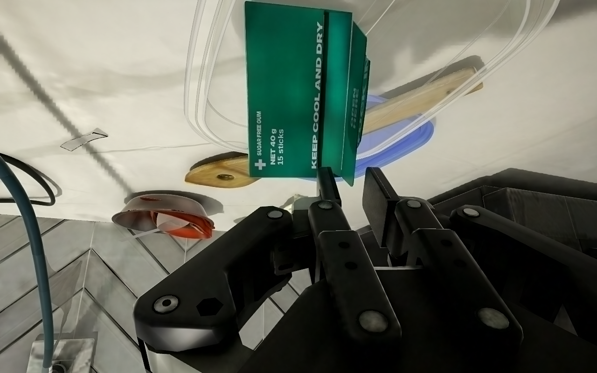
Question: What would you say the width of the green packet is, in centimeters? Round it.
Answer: To fit around the green packet, the fingers should spread 6 centimetres.

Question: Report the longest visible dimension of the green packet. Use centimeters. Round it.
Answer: Based on the photo, the length of the green packet is estimated at 9 centimetres.

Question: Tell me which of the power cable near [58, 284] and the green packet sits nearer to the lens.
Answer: Comparing the power cable near [58, 284] and the green packet, the smaller distance from the camera belongs to the green packet.

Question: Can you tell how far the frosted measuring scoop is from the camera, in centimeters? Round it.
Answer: The camera depth at the frosted measuring scoop is 53 centimetres.

